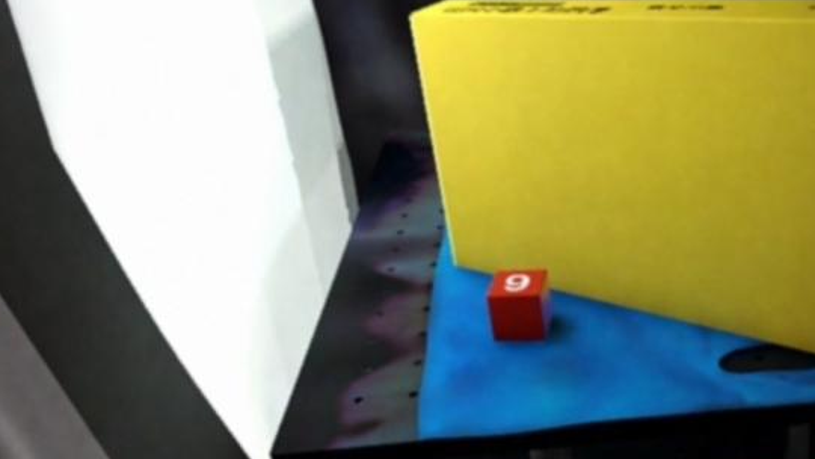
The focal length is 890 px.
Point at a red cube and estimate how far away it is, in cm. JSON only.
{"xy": [510, 302], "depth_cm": 48.6}
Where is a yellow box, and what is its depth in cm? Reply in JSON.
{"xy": [716, 138], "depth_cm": 42.7}
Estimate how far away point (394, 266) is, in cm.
61.2
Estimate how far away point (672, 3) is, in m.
0.44
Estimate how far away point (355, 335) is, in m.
0.54
